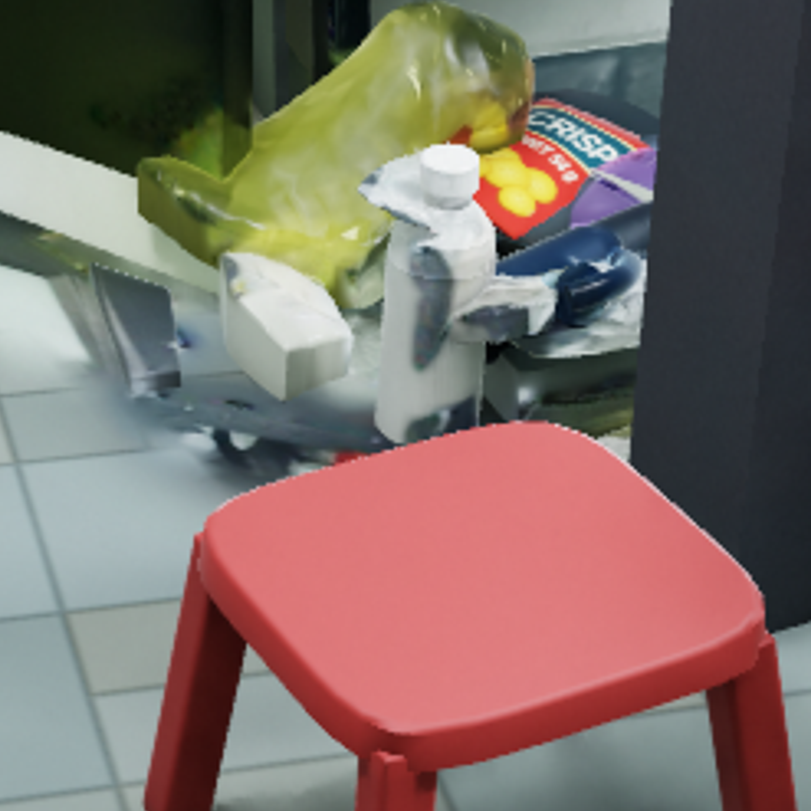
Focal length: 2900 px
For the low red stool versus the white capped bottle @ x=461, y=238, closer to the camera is the low red stool.
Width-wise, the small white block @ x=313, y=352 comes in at 11 cm.
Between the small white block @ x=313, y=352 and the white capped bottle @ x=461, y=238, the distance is 20 cm.
